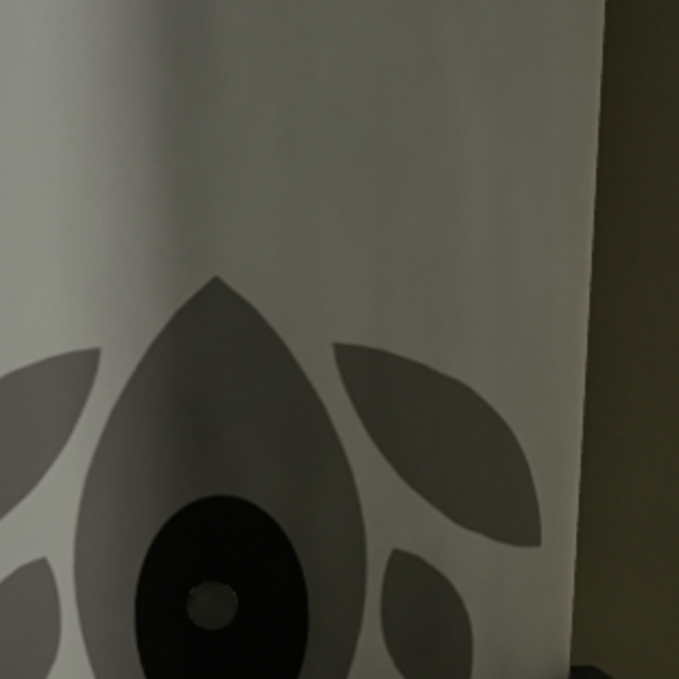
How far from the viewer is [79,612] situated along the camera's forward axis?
144mm

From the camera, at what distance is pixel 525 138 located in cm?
14.2

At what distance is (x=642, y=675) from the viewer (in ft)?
0.788

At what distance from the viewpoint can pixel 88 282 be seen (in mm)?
134

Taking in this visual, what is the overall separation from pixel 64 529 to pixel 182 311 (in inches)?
0.87

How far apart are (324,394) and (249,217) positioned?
0.054ft

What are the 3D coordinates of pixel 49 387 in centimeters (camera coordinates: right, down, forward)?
(-2.4, 0.4, 13.7)

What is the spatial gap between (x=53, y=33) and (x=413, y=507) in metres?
0.050

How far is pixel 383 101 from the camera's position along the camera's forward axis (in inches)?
5.22

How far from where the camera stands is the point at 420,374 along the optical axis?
0.141 metres

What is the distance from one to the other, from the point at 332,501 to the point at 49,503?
0.024 metres

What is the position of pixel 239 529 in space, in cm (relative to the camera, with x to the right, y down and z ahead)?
(-0.8, 1.6, 14.1)

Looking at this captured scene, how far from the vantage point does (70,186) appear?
0.132 meters

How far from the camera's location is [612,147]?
0.211m

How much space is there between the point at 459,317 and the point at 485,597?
2.7 cm

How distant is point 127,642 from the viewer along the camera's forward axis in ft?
0.473

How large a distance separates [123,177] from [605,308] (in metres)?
0.102

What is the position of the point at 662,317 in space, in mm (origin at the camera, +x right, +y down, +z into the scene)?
(42, -3, 220)
